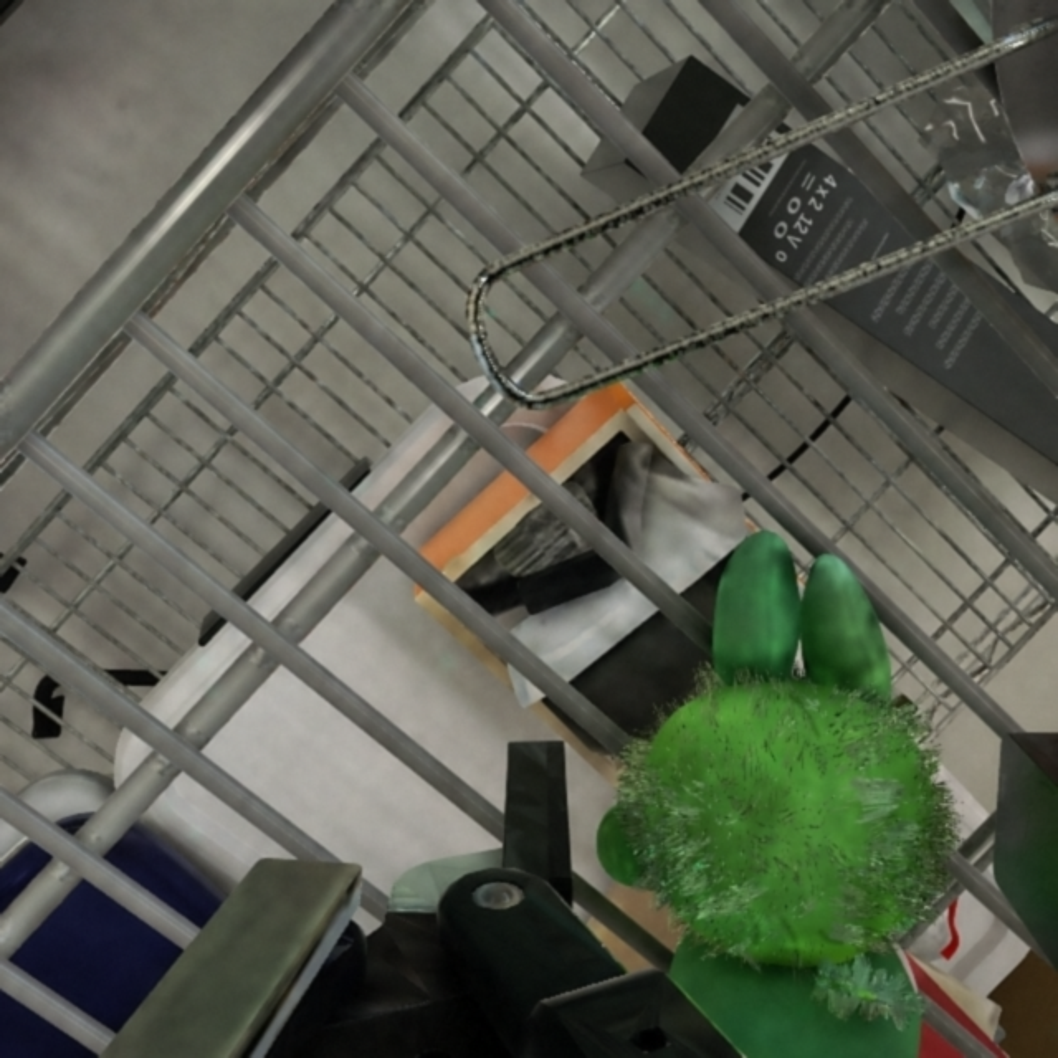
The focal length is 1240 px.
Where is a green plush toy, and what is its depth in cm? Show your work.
Location: (842, 797)
Opposite edges: (631, 767), (958, 837)
Size in pixels = √((958 − 631)² + (837 − 767)²) = 334 px
Real size ≈ 4.5 cm
Distance = focal length × real size / size in pixels = 1240 × 4.5 / 334 = 16.7 cm
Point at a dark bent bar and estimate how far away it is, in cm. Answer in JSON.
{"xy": [551, 592], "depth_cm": 53.1}
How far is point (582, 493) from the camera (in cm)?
53.0
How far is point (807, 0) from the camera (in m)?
0.733
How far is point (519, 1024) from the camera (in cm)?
10.0
